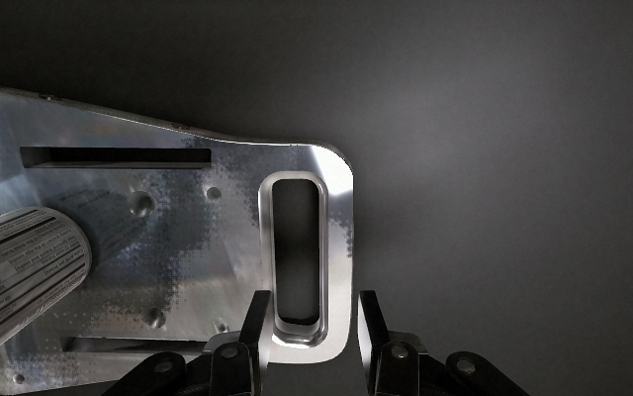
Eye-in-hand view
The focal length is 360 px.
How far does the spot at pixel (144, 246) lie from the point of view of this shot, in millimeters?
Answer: It's 195 mm away.
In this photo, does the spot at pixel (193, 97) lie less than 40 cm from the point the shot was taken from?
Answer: Yes.
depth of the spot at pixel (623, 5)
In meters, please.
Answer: Depth: 0.173 m.
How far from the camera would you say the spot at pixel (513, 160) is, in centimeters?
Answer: 19.6 cm, roughly.
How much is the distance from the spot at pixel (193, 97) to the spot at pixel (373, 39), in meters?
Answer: About 0.098 m.
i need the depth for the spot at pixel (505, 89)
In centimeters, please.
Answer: It's about 18.6 cm away.
